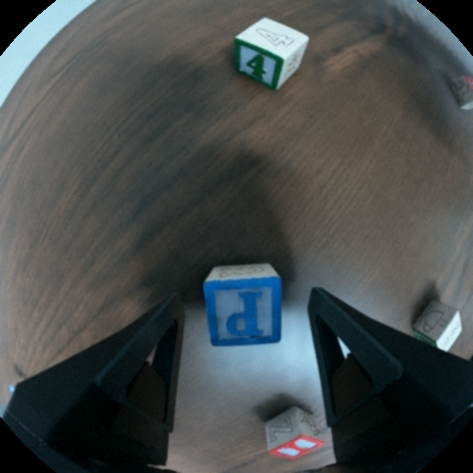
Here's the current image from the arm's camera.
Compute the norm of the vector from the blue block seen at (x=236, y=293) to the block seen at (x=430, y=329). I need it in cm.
14.8
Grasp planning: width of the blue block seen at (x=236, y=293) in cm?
3.0
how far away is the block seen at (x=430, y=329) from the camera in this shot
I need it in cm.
8.9
